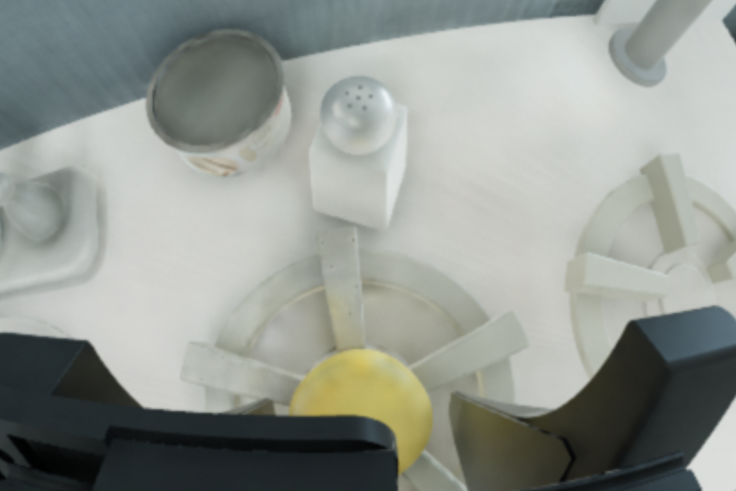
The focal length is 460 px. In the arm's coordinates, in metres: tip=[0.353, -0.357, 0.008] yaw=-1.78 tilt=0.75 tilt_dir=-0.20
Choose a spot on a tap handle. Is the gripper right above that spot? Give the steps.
Tap handle: pixel (46, 215)
Where the gripper would land: (362, 400)
Offset right in the picture ≈ -0.145 m
Offset up in the picture ≈ 0.078 m
Picture right, in the arm's axes = (cos(yaw), sin(yaw)) = (cos(-1.78), sin(-1.78)) = (-0.208, -0.978)
Picture up, in the arm's axes = (-sin(yaw), cos(yaw)) = (0.978, -0.208)
Move = offset right * picture right + offset up * picture up = -0.145 * (-0.208, -0.978) + 0.078 * (0.978, -0.208) = (0.106, 0.126) m
Goal = tip + move = (0.353, -0.357) + (0.106, 0.126) = (0.459, -0.231) m
Length of the move = sqrt(0.106^2 + 0.126^2) = 0.165 m
Lined up (within 0.02 m)? 0.165 >= 0.02, so no
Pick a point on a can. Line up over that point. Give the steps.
Can: pixel (226, 131)
Where the gripper would land: (362, 400)
Offset right in the picture ≈ -0.051 m
Offset up in the picture ≈ 0.108 m
Picture right, in the arm's axes = (cos(yaw), sin(yaw)) = (cos(-1.78), sin(-1.78)) = (-0.208, -0.978)
Picture up, in the arm's axes = (-sin(yaw), cos(yaw)) = (0.978, -0.208)
Move = offset right * picture right + offset up * picture up = -0.051 * (-0.208, -0.978) + 0.108 * (0.978, -0.208) = (0.116, 0.027) m
Goal = tip + move = (0.353, -0.357) + (0.116, 0.027) = (0.469, -0.330) m
Length of the move = sqrt(0.116^2 + 0.027^2) = 0.119 m
Lined up before the move (within 0.02 m)? 0.119 >= 0.02, so no
